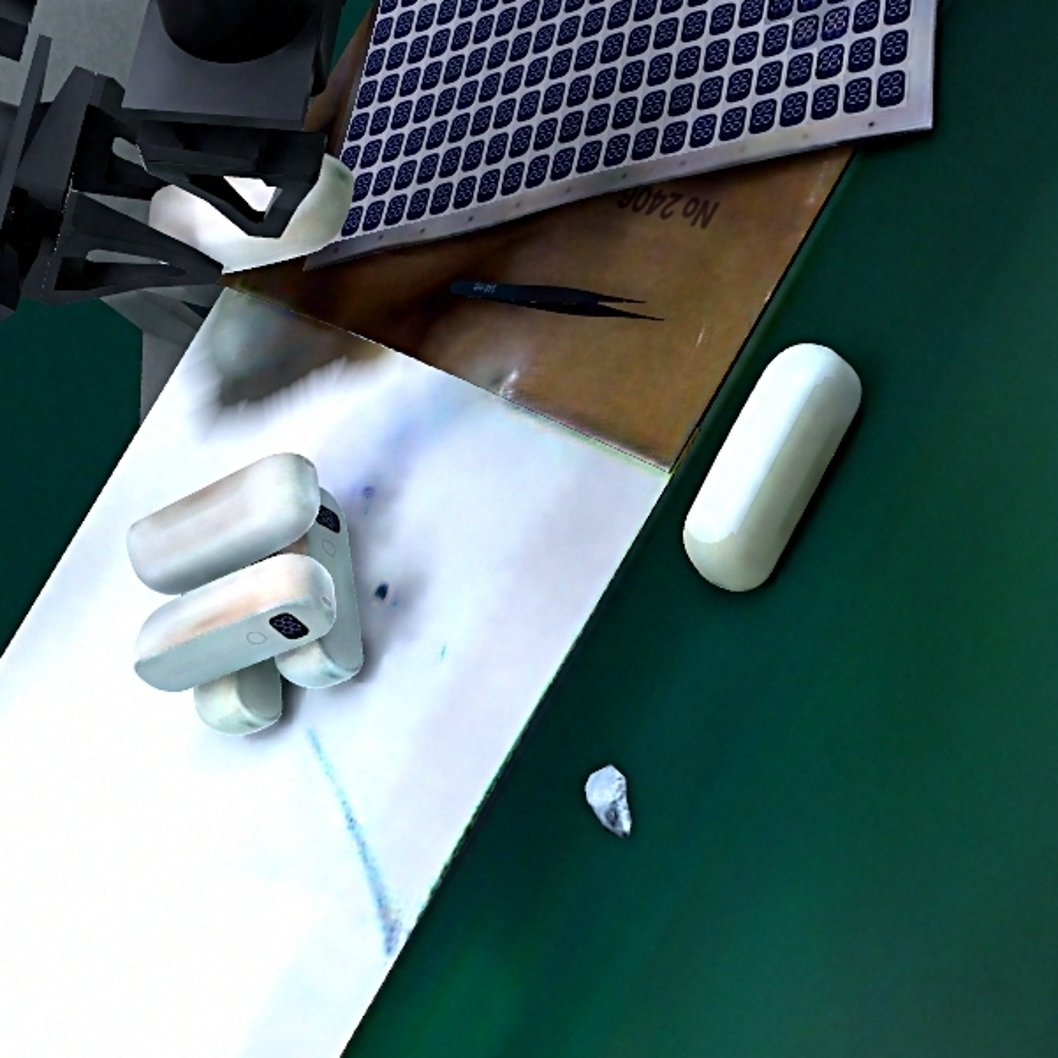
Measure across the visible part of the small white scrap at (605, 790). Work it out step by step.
Physical size: about 2.9 cm
Edge pixels: (602, 767), (613, 834)
Size in the image = sqrt((613 - 602)^2 + (834 - 767)^2) = 68 px
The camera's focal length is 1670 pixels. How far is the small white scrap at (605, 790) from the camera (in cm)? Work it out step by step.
Depth = focal length * physical size / size in the image = 1670 * 2.9 / 68 = 71.2 cm
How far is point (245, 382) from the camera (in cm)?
94.5
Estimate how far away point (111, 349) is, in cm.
237.6
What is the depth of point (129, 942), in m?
0.826
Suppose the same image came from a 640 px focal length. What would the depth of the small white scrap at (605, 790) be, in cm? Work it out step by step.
Depth = focal length * physical size / size in the image = 640 * 2.9 / 68 = 27.3 cm
